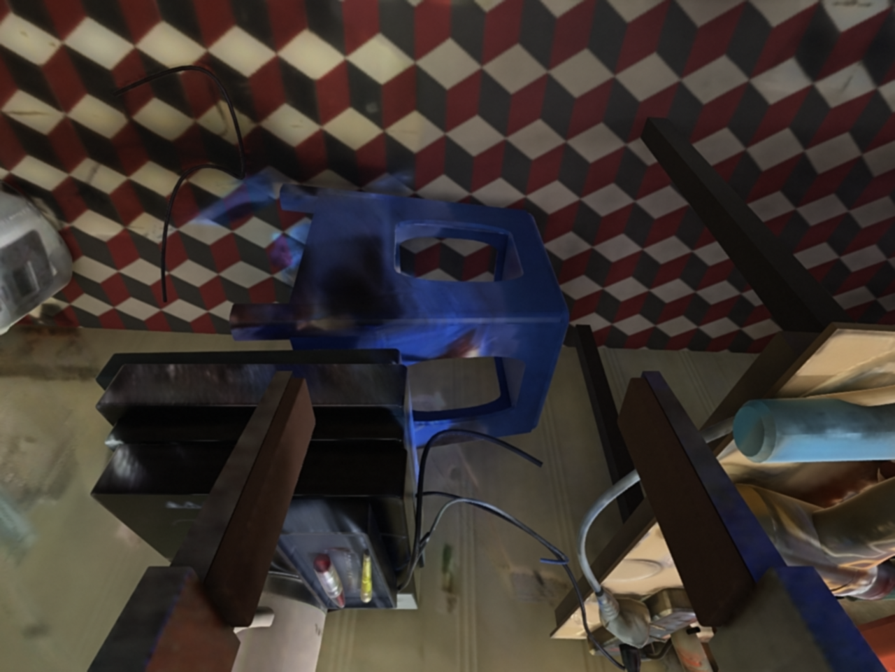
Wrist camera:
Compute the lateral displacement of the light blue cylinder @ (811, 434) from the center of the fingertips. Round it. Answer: Right by 0.19 m.
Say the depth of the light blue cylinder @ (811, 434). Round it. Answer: 0.24 m.
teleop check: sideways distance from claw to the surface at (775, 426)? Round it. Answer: Right by 0.17 m.
